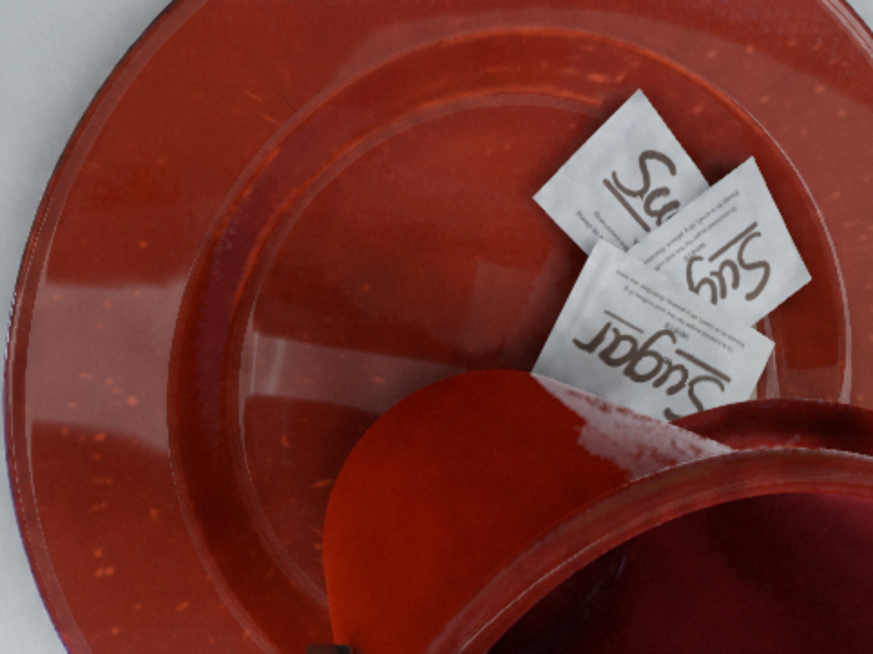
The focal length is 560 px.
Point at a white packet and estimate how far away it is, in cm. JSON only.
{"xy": [623, 198], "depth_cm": 15.3}
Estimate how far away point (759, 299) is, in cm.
16.1
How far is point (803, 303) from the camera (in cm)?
16.7
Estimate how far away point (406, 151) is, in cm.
14.9
